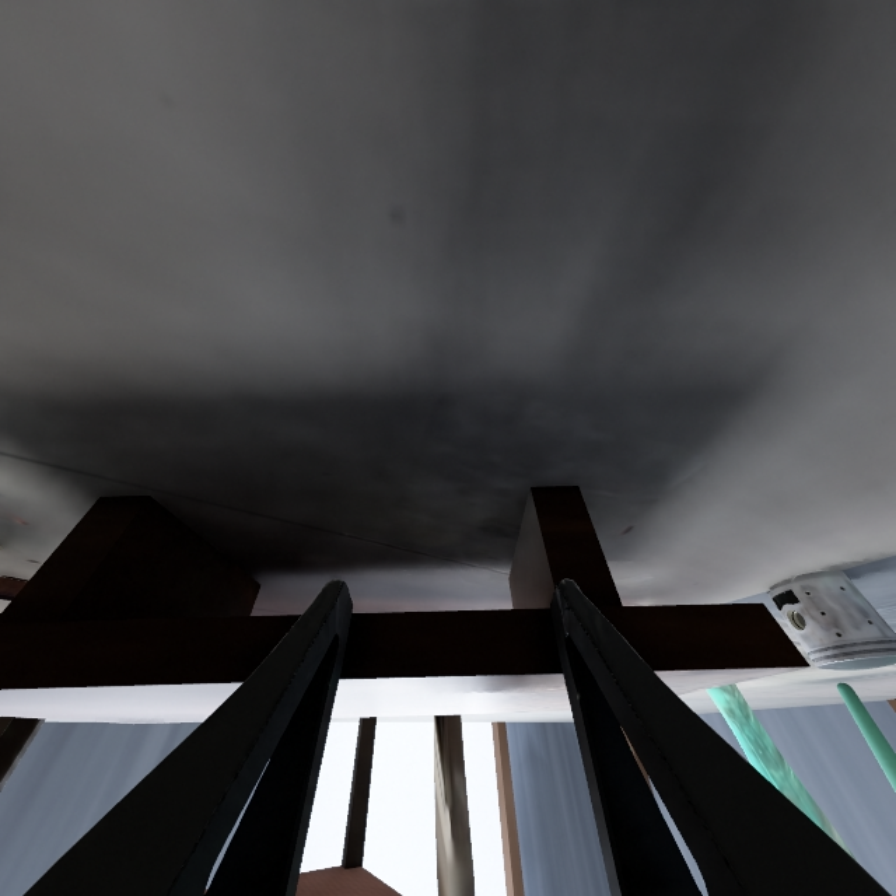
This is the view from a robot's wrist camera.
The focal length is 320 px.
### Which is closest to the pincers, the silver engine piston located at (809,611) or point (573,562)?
point (573,562)

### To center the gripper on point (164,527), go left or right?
left

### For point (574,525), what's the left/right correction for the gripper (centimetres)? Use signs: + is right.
+6

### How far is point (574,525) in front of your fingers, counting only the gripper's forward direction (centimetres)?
5

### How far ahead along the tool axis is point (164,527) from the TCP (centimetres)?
6

